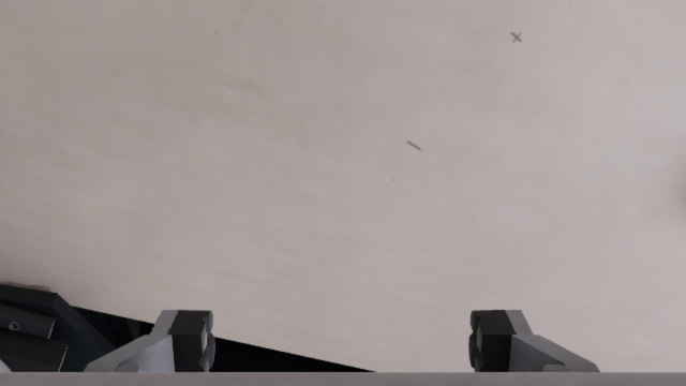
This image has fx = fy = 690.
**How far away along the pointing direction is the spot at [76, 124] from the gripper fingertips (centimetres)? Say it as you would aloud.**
Twenty-nine centimetres

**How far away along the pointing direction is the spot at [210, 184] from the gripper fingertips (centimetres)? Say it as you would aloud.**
Thirty-one centimetres

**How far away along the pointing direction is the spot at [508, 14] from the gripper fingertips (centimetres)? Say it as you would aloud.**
Thirty-one centimetres

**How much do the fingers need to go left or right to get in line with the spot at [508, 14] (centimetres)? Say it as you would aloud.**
Right by twelve centimetres

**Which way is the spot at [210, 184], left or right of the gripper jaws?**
Left

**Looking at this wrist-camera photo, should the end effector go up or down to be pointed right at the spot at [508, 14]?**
Up

